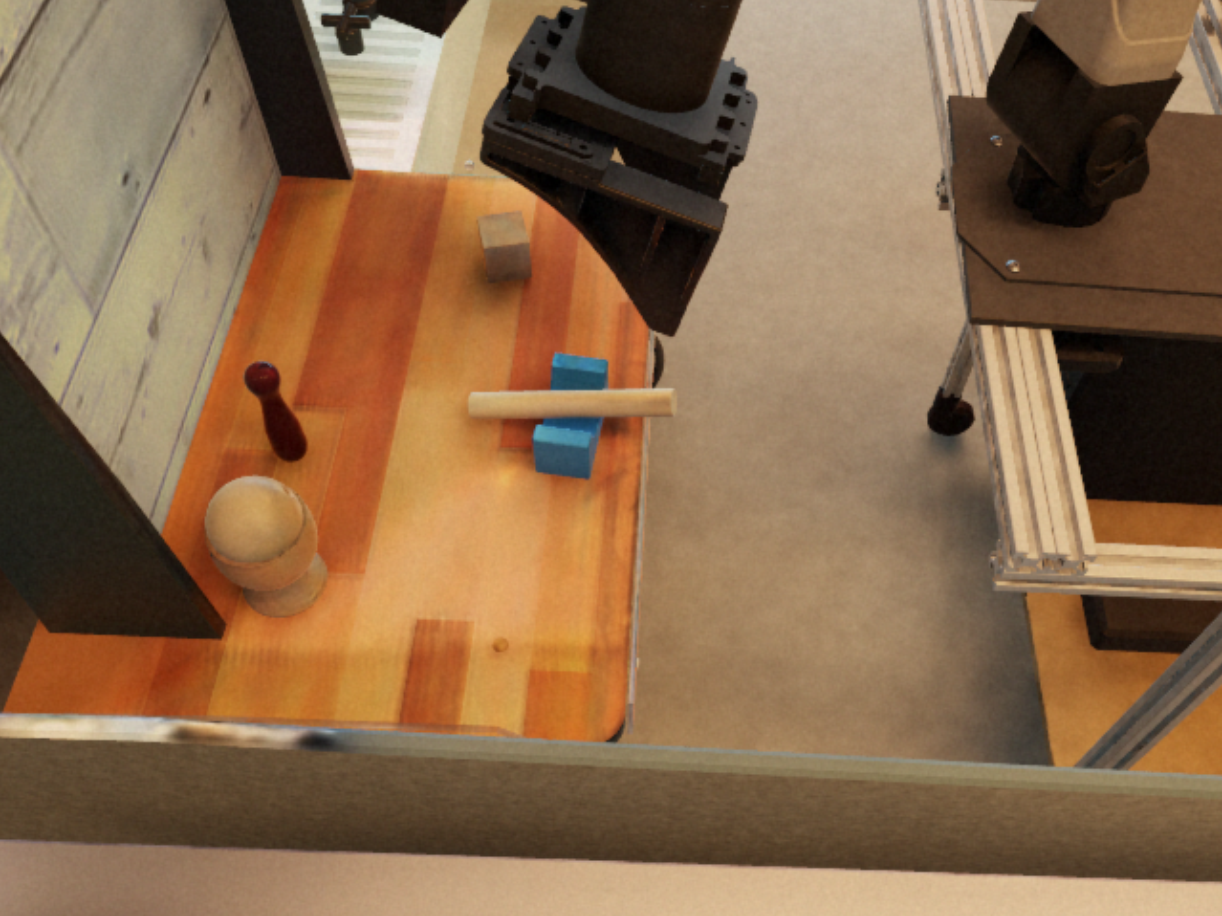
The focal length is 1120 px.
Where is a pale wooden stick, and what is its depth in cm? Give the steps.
Location: (563, 402)
Edges: (468, 406), (676, 402)
Span in pixels = √((676 - 468)² + (406 - 402)²) = 208 px
Real span ≈ 11.7 cm
Distance = focal length × real span / span in pixels = 1120 × 11.7 / 208 = 63.0 cm
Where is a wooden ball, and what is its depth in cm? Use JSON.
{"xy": [261, 503], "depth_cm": 50.5}
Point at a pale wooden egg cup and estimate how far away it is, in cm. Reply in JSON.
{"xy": [270, 591], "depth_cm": 55.5}
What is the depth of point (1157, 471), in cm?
103.2
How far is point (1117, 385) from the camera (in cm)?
93.0
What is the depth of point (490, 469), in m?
0.62
